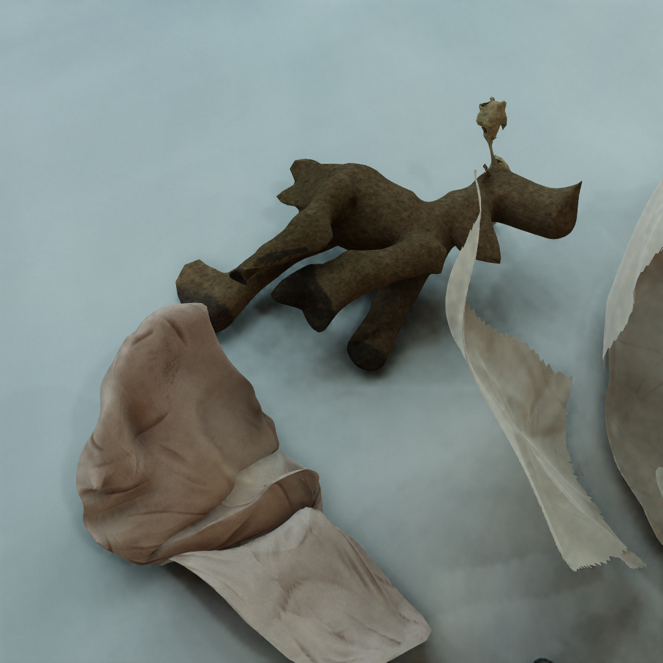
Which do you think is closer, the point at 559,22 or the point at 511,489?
the point at 511,489

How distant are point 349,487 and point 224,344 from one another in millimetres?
116

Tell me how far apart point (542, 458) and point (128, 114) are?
0.38m

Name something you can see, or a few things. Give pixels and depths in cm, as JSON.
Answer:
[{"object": "brown branching toy", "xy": [370, 203], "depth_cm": 45.1}]

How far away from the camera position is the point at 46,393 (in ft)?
1.36

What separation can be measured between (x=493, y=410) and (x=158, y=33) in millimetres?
444

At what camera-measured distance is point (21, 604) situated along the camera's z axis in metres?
0.36

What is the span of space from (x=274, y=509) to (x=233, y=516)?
2.2 centimetres

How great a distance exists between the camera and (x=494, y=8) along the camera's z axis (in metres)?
0.68

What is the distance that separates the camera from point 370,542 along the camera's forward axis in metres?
0.40

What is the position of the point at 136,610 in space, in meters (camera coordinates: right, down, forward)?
(-0.097, 0.140, 0.365)

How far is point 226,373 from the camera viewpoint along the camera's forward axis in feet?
1.24

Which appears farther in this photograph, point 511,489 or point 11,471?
point 511,489

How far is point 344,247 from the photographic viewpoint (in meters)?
0.47

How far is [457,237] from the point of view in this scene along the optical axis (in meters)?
0.46

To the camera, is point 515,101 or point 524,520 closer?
point 524,520

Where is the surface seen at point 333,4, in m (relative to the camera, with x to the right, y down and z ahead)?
(0.001, -0.286, 0.639)

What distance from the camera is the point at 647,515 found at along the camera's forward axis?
0.42 m
